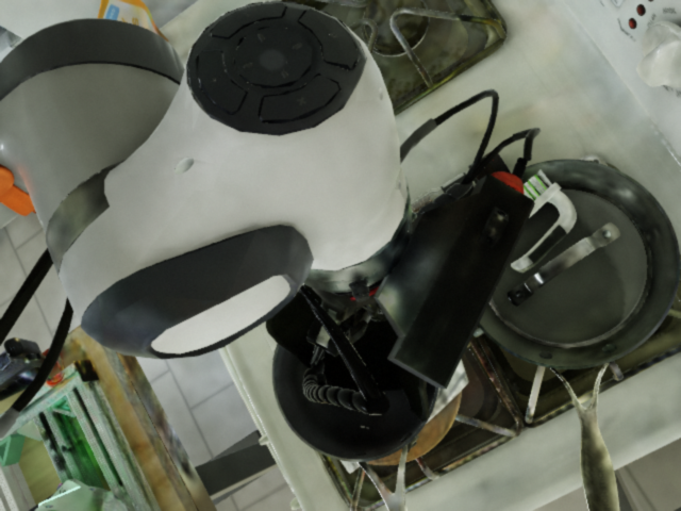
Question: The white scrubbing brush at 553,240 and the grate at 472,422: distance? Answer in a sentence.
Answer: The Euclidean distance from the white scrubbing brush at 553,240 to the grate at 472,422 measures 209 mm.

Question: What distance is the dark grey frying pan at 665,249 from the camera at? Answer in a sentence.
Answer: Measured from the camera, the dark grey frying pan at 665,249 is 626 mm away.

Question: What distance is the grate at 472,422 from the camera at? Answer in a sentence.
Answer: The image puts the grate at 472,422 at a depth of 688 mm.

